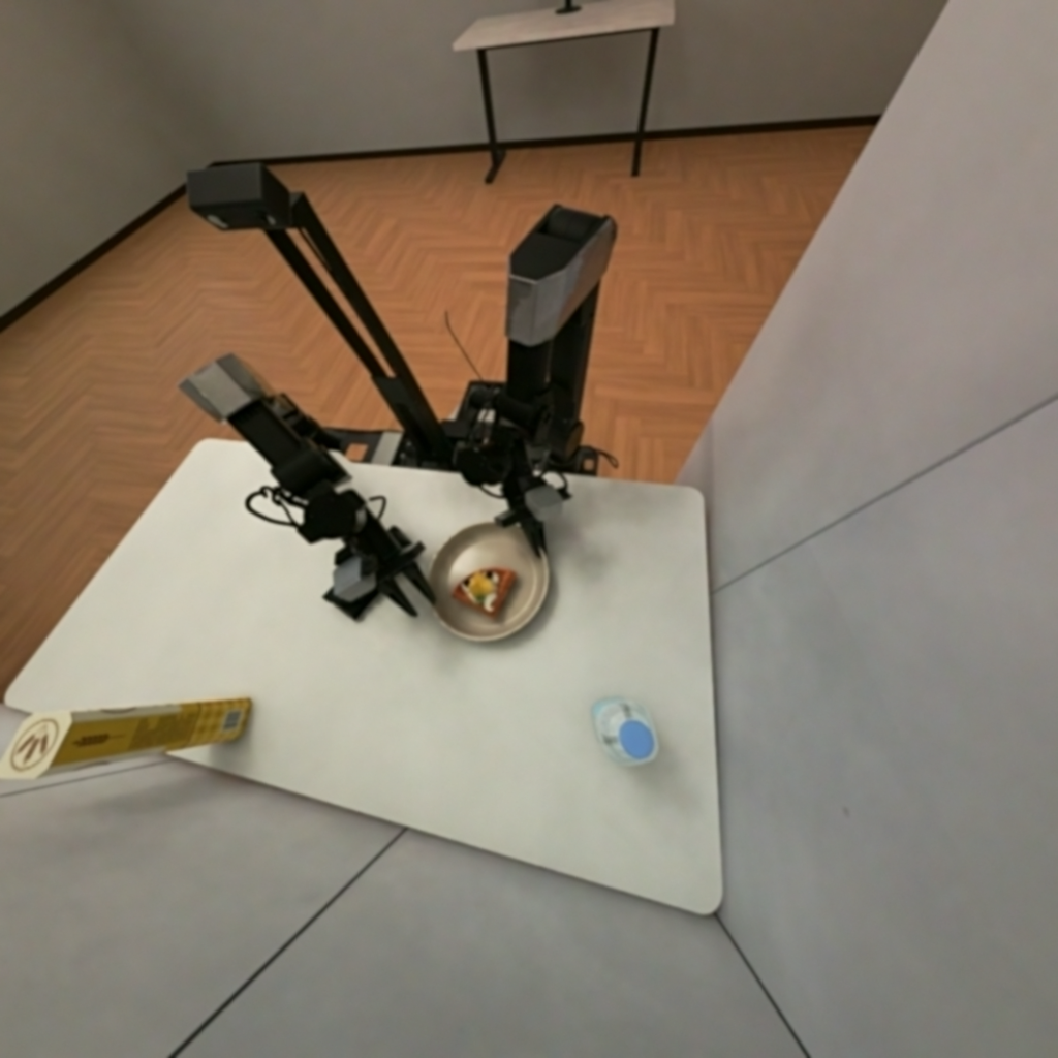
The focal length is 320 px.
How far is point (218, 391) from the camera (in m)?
0.39
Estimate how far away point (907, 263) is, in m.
0.27
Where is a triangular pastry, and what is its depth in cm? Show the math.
Pixel: (473, 592)
Endpoints: (472, 607), (492, 567)
Apparent size = sqrt((492 - 472)^2 + (607 - 567)^2) = 45 px
Physical size ≈ 7.3 cm
Depth = focal length * physical size / apparent size = 320 * 7.3 / 45 = 51.9 cm
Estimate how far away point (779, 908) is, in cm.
29.0
